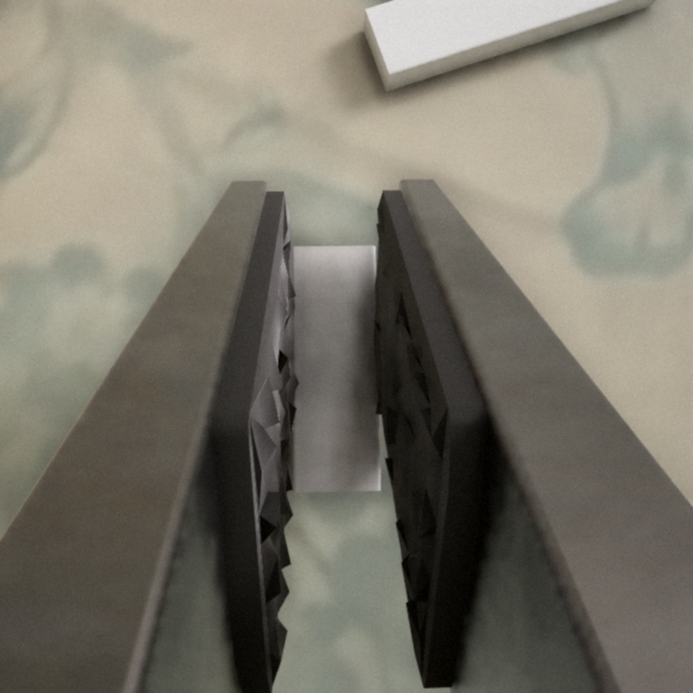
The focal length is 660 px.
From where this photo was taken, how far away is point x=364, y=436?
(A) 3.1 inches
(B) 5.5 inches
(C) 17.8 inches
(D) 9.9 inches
(A)
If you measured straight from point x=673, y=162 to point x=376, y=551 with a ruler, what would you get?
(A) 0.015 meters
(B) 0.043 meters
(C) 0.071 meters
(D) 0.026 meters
(C)
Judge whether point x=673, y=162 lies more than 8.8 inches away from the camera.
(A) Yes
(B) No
(B)
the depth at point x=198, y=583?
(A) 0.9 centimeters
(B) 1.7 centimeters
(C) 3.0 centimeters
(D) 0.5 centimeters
(C)
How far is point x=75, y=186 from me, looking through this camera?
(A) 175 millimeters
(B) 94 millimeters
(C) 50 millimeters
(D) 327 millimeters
(B)
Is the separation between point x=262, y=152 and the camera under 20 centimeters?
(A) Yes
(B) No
(A)
